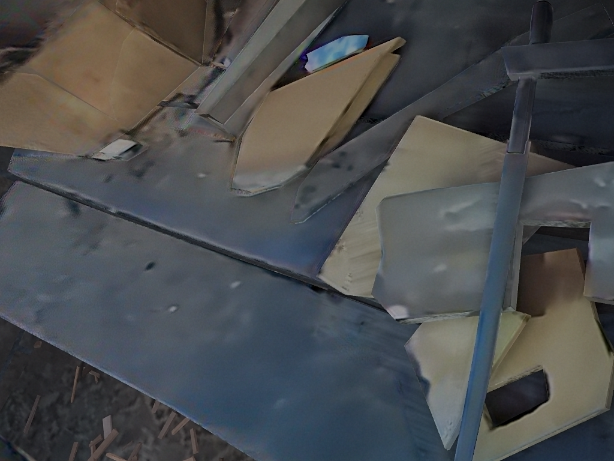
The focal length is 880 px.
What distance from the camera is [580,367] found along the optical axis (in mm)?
774

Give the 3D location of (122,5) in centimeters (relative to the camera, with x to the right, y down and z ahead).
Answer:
(-26.4, -32.3, 126.4)

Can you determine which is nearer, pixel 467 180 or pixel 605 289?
pixel 605 289

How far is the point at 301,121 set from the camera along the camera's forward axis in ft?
3.71

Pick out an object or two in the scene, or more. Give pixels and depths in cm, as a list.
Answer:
- dark grey slat (344,168): 105.4 cm
- tan wedge board (316,106): 112.4 cm
- grey plank (261,54): 116.4 cm
- grey bar (581,56): 79.6 cm

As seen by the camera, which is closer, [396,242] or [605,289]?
[605,289]

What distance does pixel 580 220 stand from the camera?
0.78 meters

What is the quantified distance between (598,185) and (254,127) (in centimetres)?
52.6

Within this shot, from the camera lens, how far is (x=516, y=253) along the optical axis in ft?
2.64

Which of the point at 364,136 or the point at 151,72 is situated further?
the point at 151,72

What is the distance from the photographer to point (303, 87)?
45.51 inches

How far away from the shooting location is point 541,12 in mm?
848

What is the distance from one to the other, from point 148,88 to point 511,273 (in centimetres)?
74.9

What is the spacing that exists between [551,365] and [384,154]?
1.112ft

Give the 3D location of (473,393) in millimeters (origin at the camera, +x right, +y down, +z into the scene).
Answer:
(148, 145, 784)

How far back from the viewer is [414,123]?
991 millimetres

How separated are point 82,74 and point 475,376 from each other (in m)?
0.80

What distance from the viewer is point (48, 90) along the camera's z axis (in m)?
1.33
